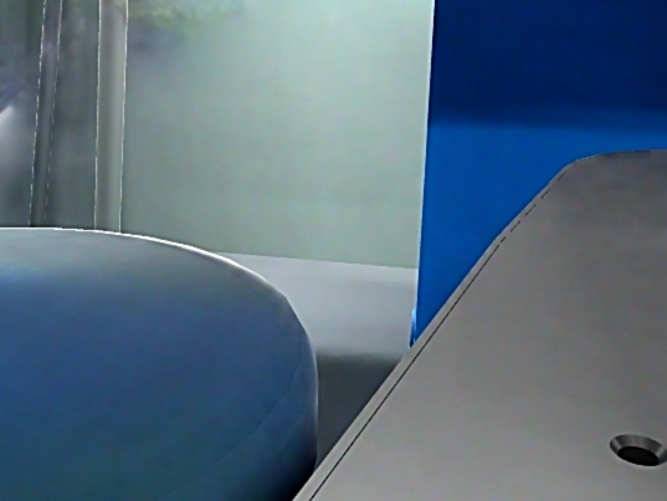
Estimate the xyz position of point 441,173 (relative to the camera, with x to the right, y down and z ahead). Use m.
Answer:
(0.090, -0.064, 0.663)

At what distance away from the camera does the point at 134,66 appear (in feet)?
4.934

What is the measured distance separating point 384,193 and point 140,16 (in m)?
0.548

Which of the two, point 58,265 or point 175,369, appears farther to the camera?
point 58,265

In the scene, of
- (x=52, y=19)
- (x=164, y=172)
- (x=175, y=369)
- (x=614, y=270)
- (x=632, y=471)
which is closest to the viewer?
(x=632, y=471)

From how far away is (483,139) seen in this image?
650mm

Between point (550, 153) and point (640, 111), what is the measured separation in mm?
76

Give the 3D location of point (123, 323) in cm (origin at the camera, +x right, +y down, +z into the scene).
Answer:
(-6.7, 2.3, 25.8)

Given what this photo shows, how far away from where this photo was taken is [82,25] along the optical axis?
149.9cm

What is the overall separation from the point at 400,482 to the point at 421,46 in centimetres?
130.2

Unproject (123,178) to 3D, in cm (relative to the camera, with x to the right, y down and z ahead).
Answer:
(-41.0, -14.1, 158.0)

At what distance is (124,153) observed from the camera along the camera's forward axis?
61.52 inches

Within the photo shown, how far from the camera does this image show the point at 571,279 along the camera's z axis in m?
0.279

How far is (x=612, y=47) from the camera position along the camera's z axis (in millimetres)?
615

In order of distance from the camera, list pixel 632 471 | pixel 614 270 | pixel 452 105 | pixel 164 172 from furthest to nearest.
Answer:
pixel 164 172, pixel 452 105, pixel 614 270, pixel 632 471

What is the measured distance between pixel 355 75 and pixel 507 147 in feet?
2.690

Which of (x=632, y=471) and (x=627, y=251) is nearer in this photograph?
(x=632, y=471)

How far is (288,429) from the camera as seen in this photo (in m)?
0.217

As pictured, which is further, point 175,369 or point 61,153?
point 61,153

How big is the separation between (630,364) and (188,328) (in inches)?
5.24

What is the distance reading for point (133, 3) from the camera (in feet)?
4.813

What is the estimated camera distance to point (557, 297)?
0.262 meters

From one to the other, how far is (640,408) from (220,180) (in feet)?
4.565
